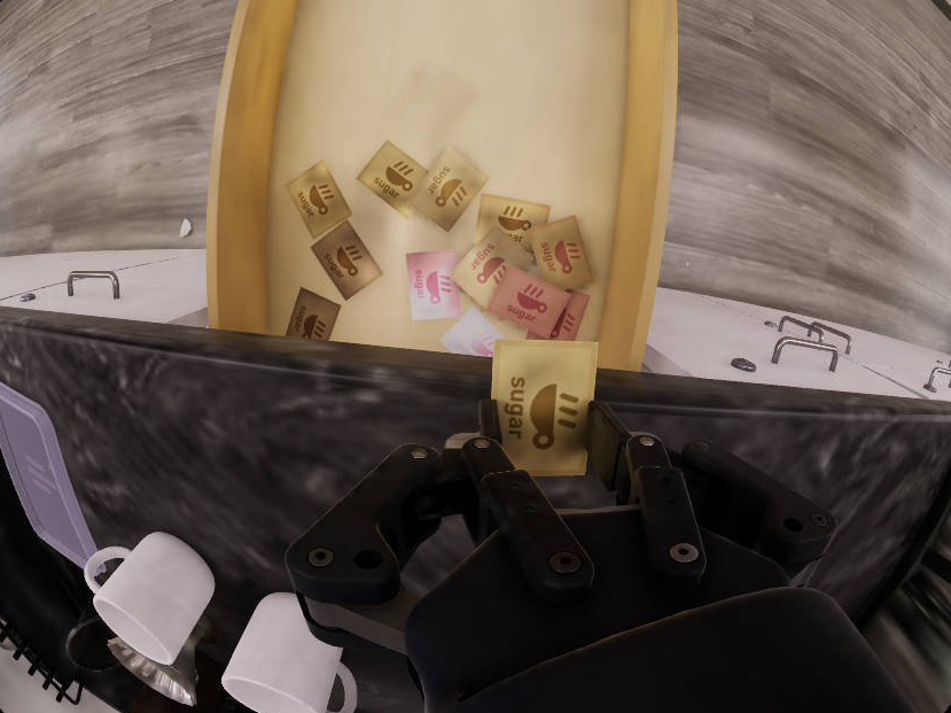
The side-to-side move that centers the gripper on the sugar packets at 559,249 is 1.7 inches right.
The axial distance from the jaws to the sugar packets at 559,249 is 7.2 inches.
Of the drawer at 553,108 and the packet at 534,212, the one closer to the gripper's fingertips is the packet.
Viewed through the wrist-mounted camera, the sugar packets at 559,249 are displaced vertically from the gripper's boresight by 2.6 inches up.
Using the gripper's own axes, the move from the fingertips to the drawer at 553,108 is 1.6 inches right, 7.4 inches up and 7.4 inches forward.
